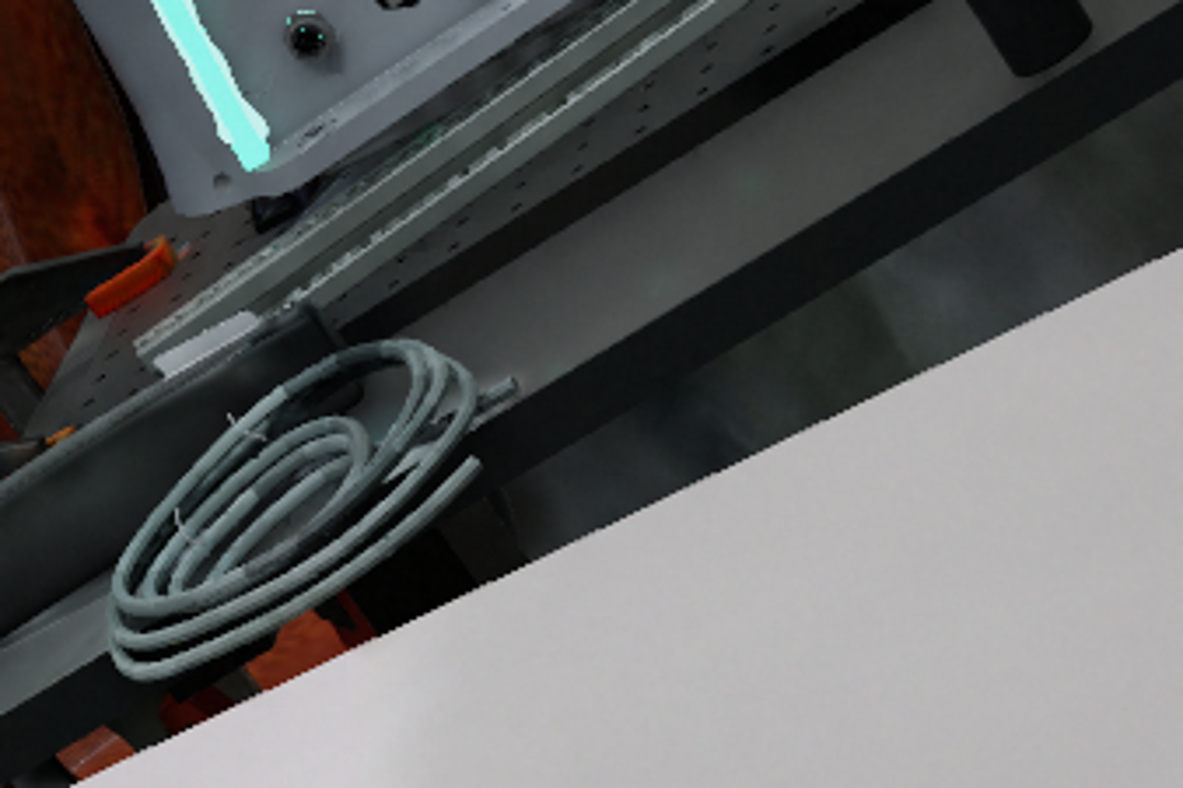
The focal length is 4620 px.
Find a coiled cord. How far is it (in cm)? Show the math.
Position in the image: (159, 530)
Endpoints: (112, 655), (461, 364)
Apparent size = sqrt((461 - 112)^2 + (655 - 364)^2) = 454 px
True size ≈ 14.1 cm
Depth = focal length * true size / apparent size = 4620 * 14.1 / 454 = 143.5 cm
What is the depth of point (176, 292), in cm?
178.2
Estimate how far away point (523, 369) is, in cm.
143.3
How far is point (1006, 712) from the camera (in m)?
0.839
